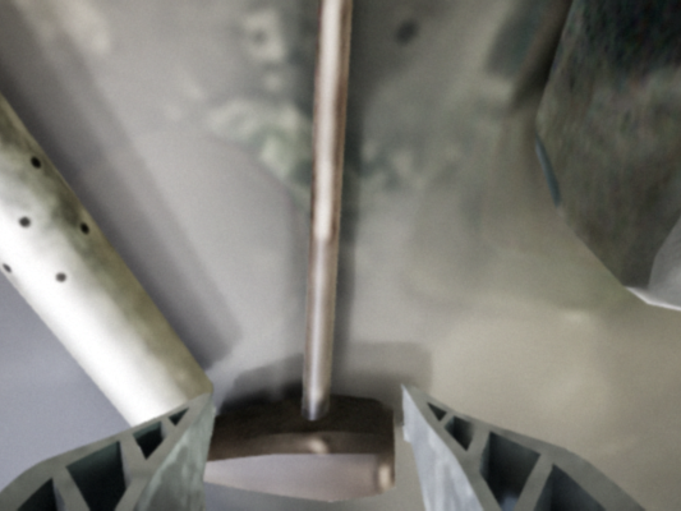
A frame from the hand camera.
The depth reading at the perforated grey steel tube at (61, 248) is 14.1 cm.
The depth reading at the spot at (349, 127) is 15.3 cm.
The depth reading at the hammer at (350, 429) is 16.9 cm.
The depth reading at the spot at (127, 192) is 16.0 cm.
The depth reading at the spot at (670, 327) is 17.7 cm.
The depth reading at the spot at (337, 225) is 15.2 cm.
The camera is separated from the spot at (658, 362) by 18.2 cm.
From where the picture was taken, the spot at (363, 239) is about 16.6 cm away.
